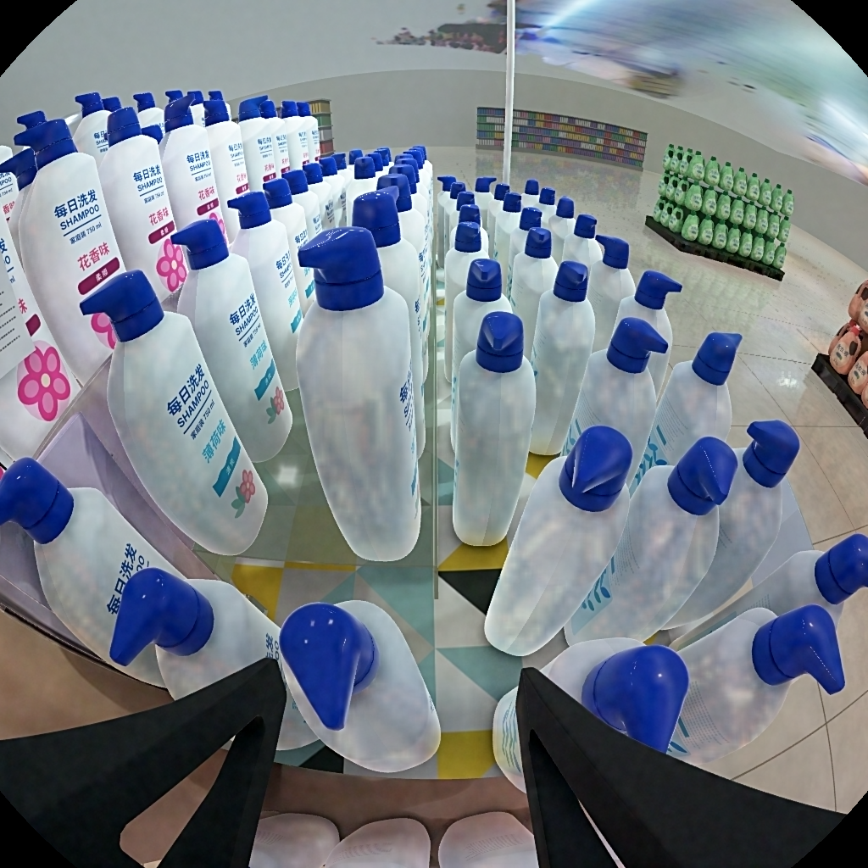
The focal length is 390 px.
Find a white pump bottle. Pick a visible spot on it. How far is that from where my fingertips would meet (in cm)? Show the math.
Where the fingertips would meet: pixel (397, 688), depth ≈ 7.7 cm
White pump bottle: pixel (381, 450), depth ≈ 20.6 cm
Ahead = object depth − fingertip depth = 20.6 − 7.7 = 12.9 cm
Right of the fingertips ≈ -1.9 cm
Down from the fingertips ≈ -5.0 cm
Total distance = √(ahead² + right² + down²) = √(12.9² + (-1.9)² + (-5.0)²) = 14.0 cm
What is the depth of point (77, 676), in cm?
15.4
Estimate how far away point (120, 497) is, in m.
0.223
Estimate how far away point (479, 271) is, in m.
0.334
